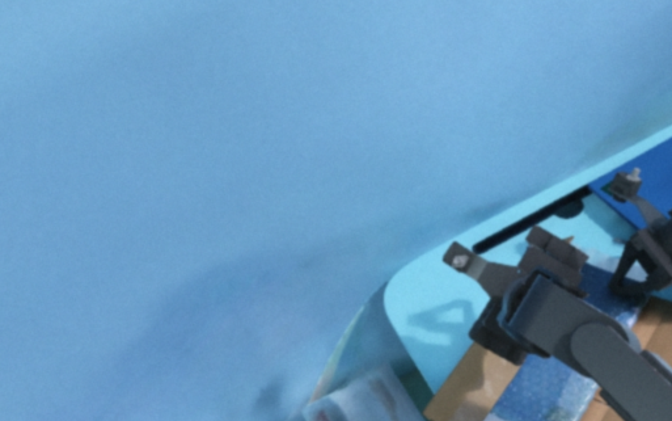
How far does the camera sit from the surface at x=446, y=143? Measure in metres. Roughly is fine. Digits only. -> 0.98
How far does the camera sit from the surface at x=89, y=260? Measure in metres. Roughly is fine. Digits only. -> 0.87
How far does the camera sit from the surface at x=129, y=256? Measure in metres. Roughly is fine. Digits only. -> 0.89
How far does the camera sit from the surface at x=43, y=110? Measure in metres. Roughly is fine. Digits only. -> 0.74
